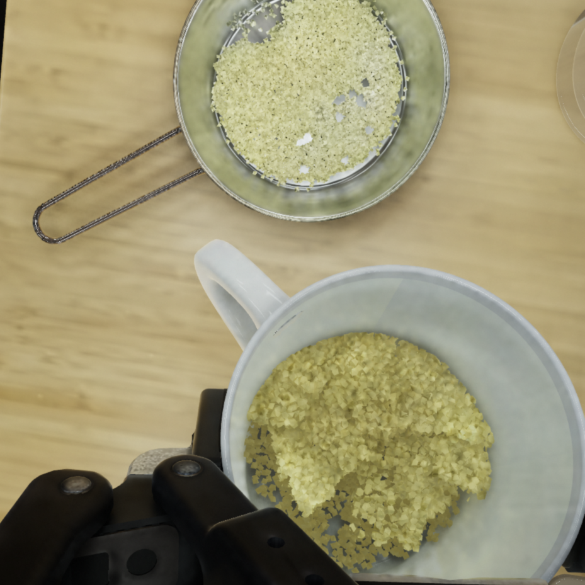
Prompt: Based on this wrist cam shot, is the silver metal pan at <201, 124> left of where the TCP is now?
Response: yes

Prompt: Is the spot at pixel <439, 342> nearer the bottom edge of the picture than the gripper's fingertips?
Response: No.

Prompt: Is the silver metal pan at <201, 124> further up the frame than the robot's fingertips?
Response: Yes.

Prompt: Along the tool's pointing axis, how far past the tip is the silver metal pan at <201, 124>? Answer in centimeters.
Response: 15.9 cm or so.

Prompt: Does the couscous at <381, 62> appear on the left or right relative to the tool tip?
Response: Easy: right.

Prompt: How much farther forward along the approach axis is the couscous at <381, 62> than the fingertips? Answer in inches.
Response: Approximately 6.5 in.

